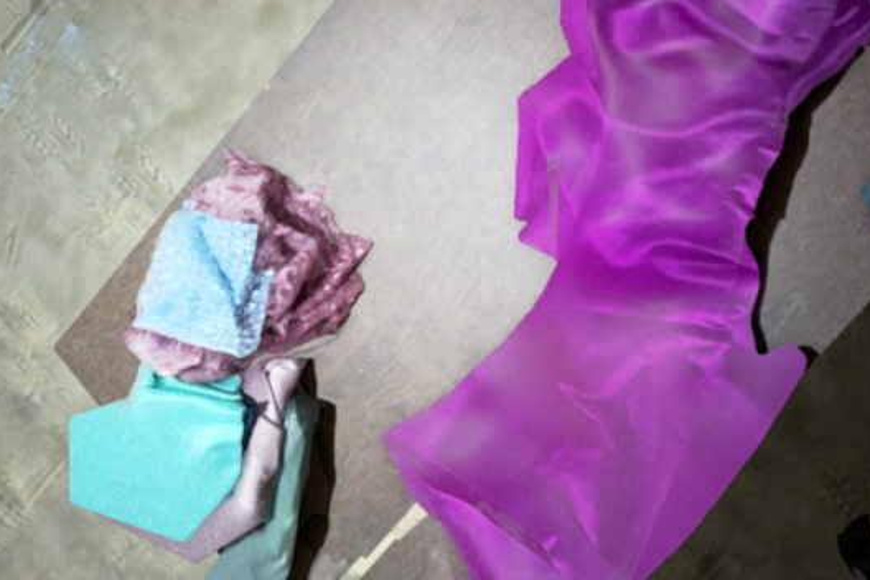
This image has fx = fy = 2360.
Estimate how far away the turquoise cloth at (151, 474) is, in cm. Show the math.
True size ≈ 22.7 cm
Opposite edges: (143, 528), (167, 376)
Size in the image = √((167 - 143)² + (528 - 376)²) = 154 px
Depth = focal length · true size / size in the image = 2360 · 22.7 / 154 = 347.9 cm
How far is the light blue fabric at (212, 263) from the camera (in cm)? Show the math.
True size ≈ 18.2 cm
Opposite edges: (192, 344), (224, 219)
Size in the image = √((224 - 192)² + (344 - 219)²) = 129 px
Depth = focal length · true size / size in the image = 2360 · 18.2 / 129 = 333.0 cm
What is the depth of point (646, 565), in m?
3.251
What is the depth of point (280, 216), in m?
3.400
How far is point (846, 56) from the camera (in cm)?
313.5
